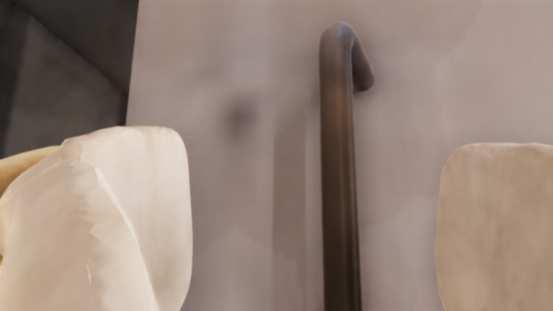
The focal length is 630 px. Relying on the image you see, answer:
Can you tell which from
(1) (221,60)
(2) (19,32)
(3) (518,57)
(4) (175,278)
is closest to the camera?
(4) (175,278)

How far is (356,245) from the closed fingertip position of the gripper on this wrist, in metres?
0.015

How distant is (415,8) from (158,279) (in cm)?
10.9

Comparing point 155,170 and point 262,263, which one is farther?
point 262,263

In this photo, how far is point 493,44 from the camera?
155 millimetres

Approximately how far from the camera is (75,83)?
0.513 m

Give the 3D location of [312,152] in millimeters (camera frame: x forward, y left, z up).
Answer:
(161, -9, 1)

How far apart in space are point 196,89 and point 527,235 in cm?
12.3

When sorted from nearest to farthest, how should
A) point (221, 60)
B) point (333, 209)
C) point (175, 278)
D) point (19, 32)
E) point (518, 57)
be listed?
point (175, 278), point (333, 209), point (518, 57), point (221, 60), point (19, 32)

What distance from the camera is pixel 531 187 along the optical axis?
73 millimetres

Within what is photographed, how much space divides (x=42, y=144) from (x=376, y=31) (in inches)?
14.16

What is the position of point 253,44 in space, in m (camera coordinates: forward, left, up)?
(0.180, 0.007, 0.032)

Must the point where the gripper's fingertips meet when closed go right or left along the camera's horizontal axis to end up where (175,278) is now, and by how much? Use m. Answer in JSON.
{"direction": "left", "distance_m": 0.022}

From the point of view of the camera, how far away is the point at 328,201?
0.394 feet

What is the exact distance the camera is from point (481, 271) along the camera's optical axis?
90 mm

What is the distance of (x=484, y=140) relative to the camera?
5.79 inches

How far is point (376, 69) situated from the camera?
0.537 ft

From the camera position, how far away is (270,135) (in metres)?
0.167

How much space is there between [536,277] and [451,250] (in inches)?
1.09

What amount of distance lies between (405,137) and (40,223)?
12.5cm

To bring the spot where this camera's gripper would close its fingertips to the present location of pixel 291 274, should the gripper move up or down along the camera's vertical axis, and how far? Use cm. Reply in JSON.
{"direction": "down", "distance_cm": 2.0}

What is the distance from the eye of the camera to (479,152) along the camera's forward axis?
0.295 ft

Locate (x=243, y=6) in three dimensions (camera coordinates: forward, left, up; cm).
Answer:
(18.6, 1.0, 4.4)

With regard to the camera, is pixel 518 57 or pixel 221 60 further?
pixel 221 60

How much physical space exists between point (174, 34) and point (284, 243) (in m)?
0.076

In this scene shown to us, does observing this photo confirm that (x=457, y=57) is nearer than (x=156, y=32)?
Yes

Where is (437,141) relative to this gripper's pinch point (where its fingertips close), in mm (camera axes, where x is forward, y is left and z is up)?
(43, -32, 12)
